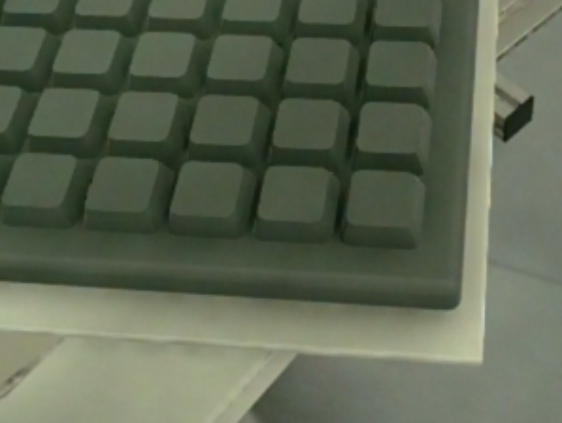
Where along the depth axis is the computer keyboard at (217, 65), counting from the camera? ~9.1 inches
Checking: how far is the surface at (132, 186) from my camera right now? ~8.5 inches
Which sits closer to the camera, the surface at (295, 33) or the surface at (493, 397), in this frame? the surface at (295, 33)
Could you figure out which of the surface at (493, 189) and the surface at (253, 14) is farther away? the surface at (493, 189)
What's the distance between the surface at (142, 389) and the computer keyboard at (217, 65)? ~3.0 inches
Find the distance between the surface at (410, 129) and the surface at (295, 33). ~1.8 inches
